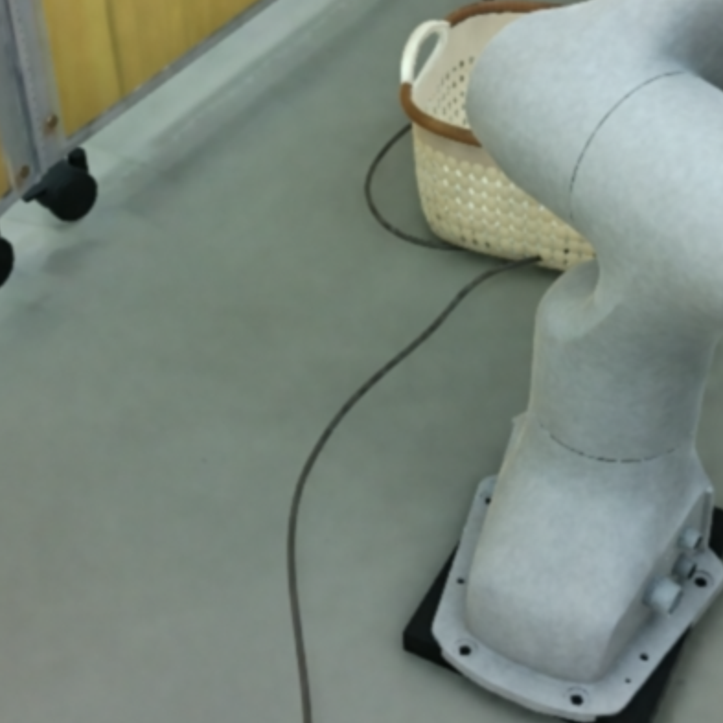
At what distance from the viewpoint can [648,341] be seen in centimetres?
79.0

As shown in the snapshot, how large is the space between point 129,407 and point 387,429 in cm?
21.5

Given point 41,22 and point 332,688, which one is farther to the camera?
point 41,22

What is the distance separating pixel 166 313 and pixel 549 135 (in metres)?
0.549

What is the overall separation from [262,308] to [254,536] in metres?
0.259

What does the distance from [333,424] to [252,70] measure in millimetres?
556

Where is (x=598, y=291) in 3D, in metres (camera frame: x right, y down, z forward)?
(0.136, -0.040, 0.795)

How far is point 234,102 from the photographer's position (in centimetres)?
148.1

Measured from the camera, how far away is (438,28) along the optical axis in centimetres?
127.5

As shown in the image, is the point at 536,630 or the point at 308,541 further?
the point at 308,541

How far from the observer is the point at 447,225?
1.259m

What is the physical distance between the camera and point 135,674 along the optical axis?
966 millimetres

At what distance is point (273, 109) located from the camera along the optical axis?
146.8cm

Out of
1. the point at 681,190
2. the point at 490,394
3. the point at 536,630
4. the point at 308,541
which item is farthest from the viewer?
the point at 490,394

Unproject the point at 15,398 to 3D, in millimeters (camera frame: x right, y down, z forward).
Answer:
(-290, 31, 1165)

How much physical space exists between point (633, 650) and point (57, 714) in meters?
0.388

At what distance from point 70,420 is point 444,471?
311 mm

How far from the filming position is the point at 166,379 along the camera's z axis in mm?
1175

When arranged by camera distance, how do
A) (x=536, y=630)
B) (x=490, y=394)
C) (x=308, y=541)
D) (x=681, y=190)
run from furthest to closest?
(x=490, y=394) > (x=308, y=541) > (x=536, y=630) > (x=681, y=190)

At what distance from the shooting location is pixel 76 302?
1.251m

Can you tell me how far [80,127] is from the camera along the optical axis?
1.305 meters

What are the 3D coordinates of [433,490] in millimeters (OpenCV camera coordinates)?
(55, 99, 1077)
